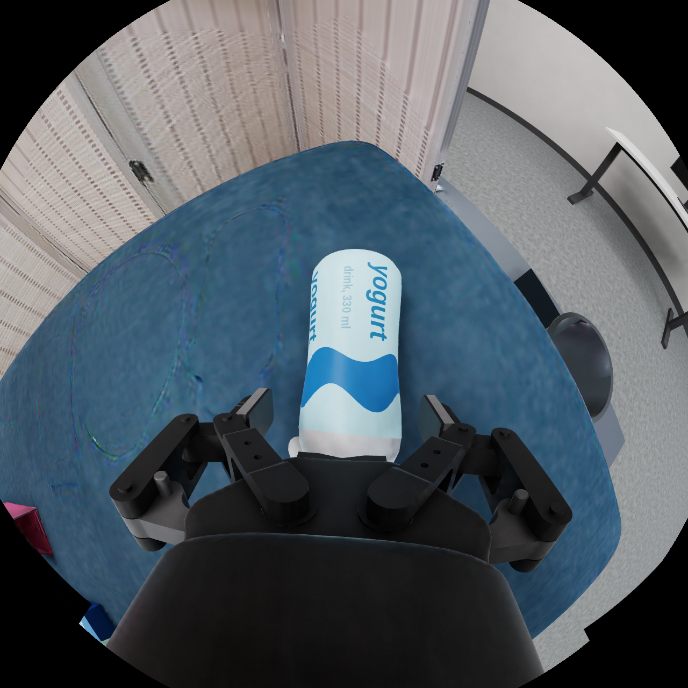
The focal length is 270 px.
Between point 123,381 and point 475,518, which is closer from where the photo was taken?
point 475,518

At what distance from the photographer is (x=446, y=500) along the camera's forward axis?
0.06m

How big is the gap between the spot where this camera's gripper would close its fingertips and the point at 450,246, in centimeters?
19.8

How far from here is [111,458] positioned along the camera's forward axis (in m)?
0.18

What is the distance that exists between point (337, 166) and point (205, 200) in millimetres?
176

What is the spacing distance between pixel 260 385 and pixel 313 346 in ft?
0.23

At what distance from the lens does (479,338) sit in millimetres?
218

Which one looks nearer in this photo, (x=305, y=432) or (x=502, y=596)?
(x=502, y=596)

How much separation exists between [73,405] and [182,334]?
192 millimetres

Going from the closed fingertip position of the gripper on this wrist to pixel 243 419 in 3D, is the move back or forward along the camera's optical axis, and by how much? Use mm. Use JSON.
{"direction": "back", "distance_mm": 42}

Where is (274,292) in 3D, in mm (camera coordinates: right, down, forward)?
(-63, -46, 231)

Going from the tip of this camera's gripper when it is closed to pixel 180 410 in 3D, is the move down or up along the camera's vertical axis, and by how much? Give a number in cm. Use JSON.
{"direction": "down", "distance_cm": 2.4}

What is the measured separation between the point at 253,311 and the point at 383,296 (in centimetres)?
12.2

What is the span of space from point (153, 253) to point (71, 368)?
186 millimetres

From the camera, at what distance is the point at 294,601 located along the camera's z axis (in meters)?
0.02

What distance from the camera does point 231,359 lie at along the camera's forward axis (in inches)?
8.37

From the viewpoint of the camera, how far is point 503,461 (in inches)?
3.13

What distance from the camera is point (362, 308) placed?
15.8 cm

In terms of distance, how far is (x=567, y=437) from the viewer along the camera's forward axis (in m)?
0.19

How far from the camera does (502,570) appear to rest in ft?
0.49

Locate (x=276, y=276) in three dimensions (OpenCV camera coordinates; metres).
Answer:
(-0.063, -0.063, 0.237)

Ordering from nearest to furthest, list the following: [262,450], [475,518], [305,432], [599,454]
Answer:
[475,518], [262,450], [305,432], [599,454]

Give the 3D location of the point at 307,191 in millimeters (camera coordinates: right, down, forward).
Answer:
(-42, -179, 273)

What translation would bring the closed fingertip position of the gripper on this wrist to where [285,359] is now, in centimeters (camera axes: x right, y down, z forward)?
(-4.9, -2.2, 5.9)

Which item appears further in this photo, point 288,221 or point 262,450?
point 288,221

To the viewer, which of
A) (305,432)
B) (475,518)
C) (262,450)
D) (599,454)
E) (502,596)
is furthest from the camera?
(599,454)
